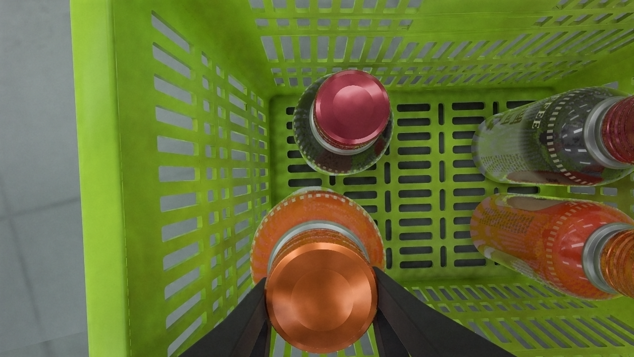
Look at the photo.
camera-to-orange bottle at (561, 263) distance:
17.2 cm
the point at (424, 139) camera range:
27.4 cm
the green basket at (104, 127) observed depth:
8.8 cm
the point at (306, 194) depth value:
13.0 cm
